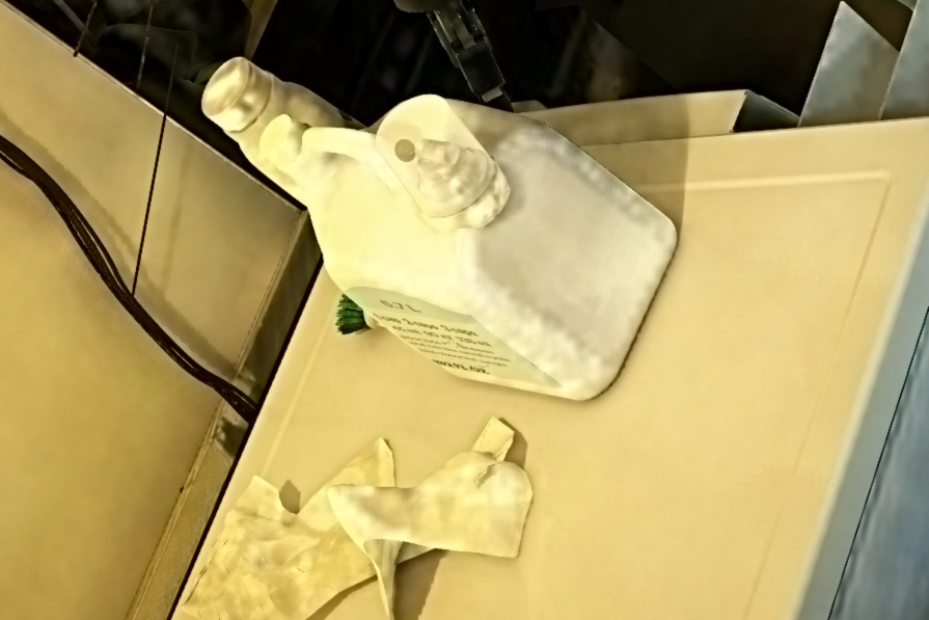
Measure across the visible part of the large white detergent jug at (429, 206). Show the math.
Real span ≈ 29.8 cm
Endpoints: (304, 131), (636, 331)
Span in the image = √((636 - 304)² + (331 - 131)²) = 388 px
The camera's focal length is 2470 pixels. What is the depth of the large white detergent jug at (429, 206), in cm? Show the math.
Distance from the camera = focal length · real span / span in the image = 2470 · 29.8 / 388 = 189.7 cm
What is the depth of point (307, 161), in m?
1.937
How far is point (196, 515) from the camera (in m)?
2.294
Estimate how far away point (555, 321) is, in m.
1.865
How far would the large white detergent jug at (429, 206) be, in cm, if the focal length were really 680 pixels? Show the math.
Distance from the camera = focal length · real span / span in the image = 680 · 29.8 / 388 = 52.2 cm
